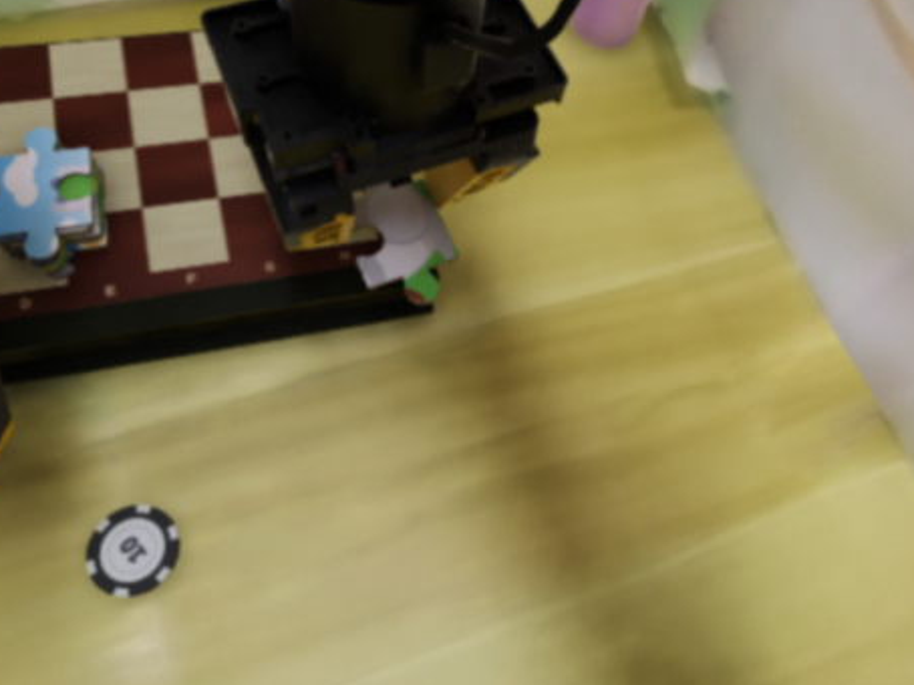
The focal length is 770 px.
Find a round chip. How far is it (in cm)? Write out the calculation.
Position in the image: (141, 555)
Endpoints: (86, 551), (178, 551)
Size in pixels = 178 − 86 = 92 px
Physical size ≈ 4.0 cm
Distance from the camera = focal length × physical size ÷ size in pixels = 770 × 4.0 ÷ 92 = 33.5 cm
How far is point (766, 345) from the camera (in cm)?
43.8
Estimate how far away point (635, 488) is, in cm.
39.3
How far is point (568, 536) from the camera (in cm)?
37.9
